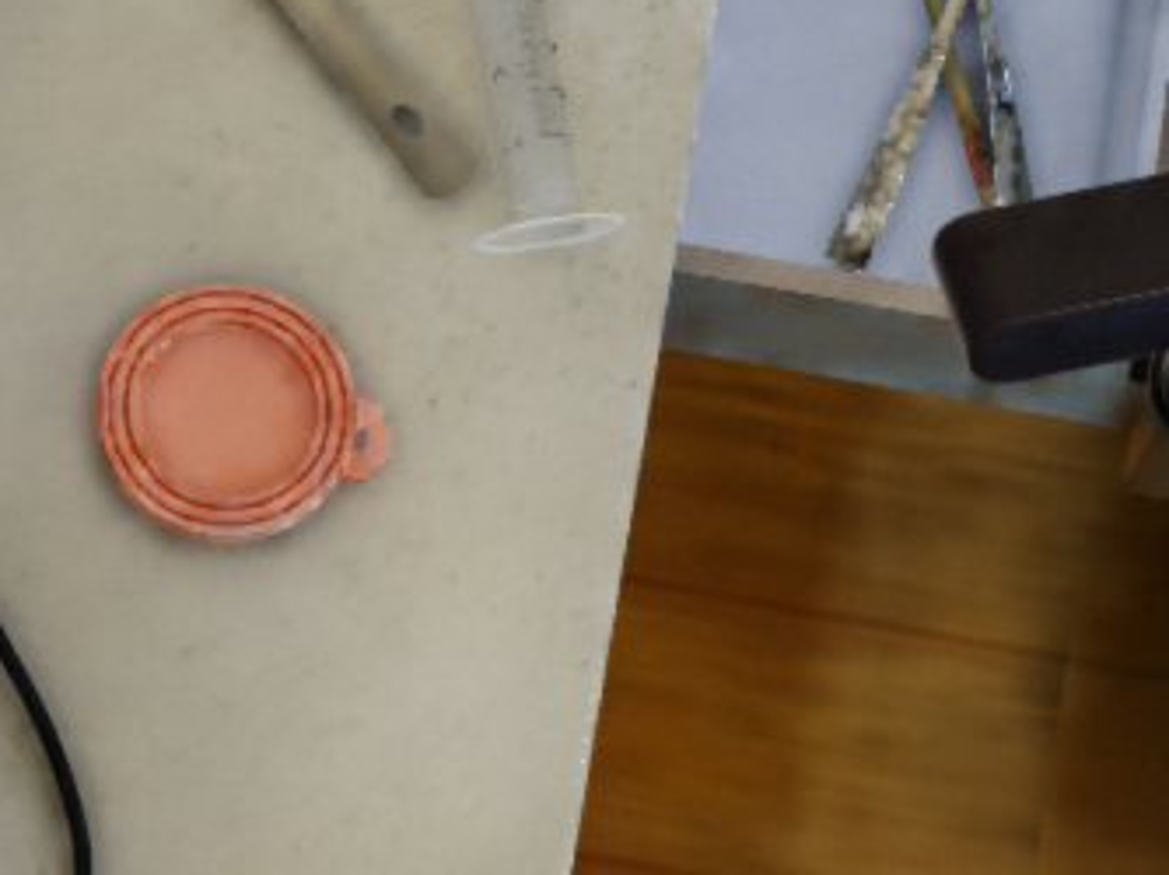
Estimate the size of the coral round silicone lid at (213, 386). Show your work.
Real size ≈ 9.4 cm
Edge pixels: (161, 300), (295, 521)
Apparent size = √((295 − 161)² + (521 − 300)²) = 258 px
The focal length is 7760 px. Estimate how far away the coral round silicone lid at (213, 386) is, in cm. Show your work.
Distance from the camera = focal length × real size ÷ apparent size = 7760 × 9.4 ÷ 258 = 282.7 cm
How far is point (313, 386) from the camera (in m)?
2.77
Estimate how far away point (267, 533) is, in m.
2.76
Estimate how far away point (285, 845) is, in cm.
272.9
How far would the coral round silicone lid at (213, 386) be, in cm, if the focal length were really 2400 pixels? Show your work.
Distance from the camera = focal length × real size ÷ apparent size = 2400 × 9.4 ÷ 258 = 87.4 cm
